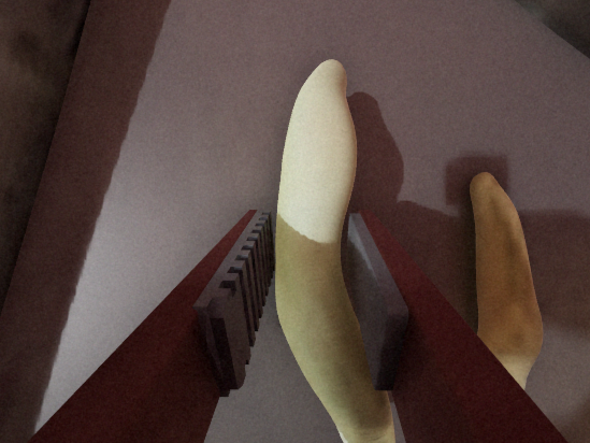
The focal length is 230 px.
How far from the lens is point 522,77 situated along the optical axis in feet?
0.46

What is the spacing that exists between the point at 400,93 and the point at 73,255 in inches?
6.07

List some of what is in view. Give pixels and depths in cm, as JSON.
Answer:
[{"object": "curved cream strip", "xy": [313, 217], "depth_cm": 6.1}, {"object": "slender curved strip", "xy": [503, 265], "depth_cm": 10.9}]

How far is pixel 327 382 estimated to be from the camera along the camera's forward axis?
0.06 m

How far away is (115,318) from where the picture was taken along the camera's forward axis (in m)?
0.09

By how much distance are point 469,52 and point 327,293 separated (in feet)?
0.54

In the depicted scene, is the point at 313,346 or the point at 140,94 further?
the point at 140,94

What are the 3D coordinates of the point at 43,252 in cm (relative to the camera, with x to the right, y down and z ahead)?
(-8.1, 1.0, 8.3)

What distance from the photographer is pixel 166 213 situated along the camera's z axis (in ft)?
0.30

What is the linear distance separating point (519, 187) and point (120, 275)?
0.21 metres

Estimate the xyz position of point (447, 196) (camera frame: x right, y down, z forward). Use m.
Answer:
(0.085, -0.014, 0.123)

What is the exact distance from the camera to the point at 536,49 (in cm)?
14.6

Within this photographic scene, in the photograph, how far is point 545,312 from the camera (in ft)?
0.45

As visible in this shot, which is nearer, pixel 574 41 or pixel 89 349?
pixel 89 349

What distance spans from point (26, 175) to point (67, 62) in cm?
4.0

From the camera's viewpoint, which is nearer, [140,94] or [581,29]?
[140,94]

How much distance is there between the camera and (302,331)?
0.06 m

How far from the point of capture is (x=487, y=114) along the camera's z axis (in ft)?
0.43
